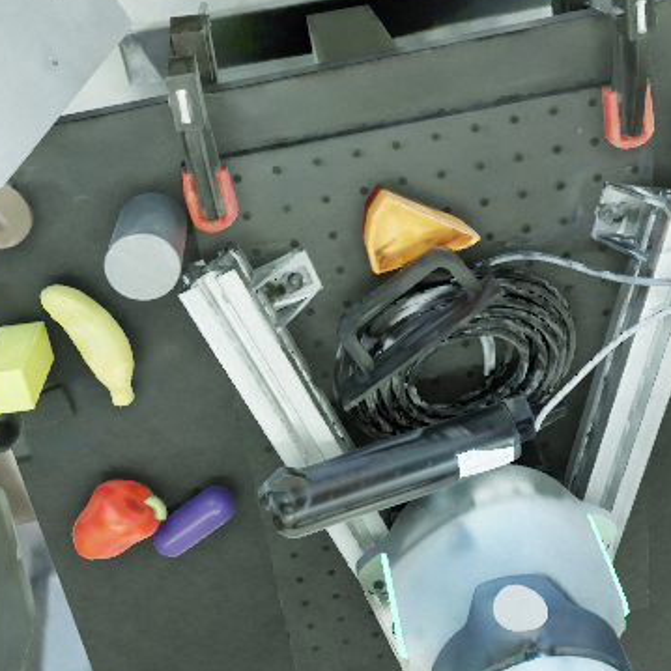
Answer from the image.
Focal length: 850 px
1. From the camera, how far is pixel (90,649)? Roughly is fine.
roughly 73 cm
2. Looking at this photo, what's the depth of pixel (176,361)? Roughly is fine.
roughly 60 cm
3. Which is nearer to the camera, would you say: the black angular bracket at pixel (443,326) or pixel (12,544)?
pixel (12,544)
